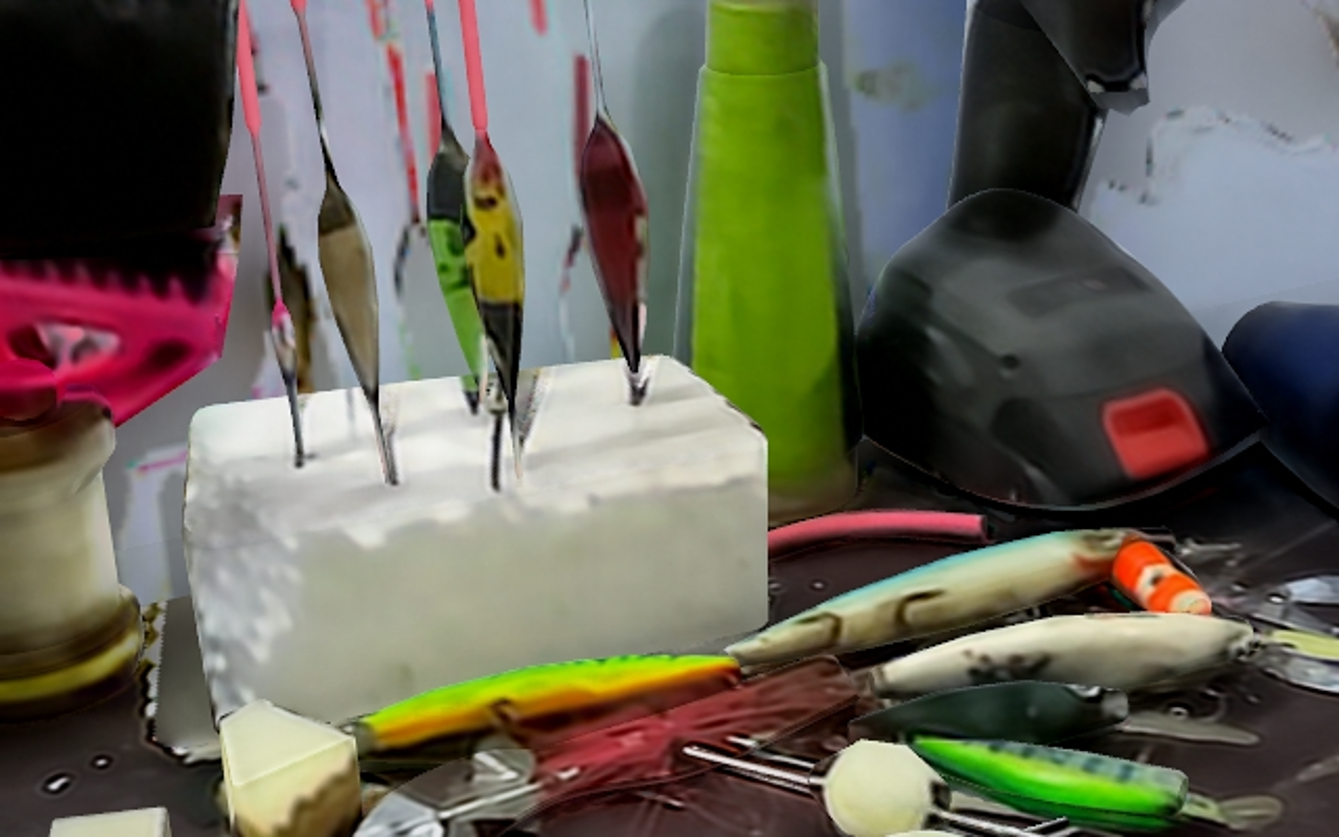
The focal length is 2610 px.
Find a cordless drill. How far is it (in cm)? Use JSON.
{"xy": [969, 325], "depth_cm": 74.6}
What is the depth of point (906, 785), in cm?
59.9
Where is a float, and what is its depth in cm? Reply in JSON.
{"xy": [494, 231], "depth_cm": 64.5}
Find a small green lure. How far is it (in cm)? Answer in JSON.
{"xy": [1118, 779], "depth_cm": 60.9}
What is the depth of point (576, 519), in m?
0.680
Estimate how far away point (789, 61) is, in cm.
73.3
